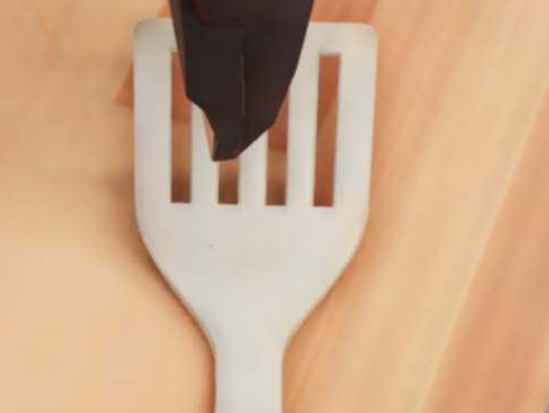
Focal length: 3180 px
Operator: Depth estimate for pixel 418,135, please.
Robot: Roughly 47 cm.
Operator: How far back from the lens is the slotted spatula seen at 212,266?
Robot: 45 cm from the camera.
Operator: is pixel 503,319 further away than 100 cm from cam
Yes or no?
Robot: no
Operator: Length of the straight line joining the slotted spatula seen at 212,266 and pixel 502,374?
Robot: 4 cm or so.
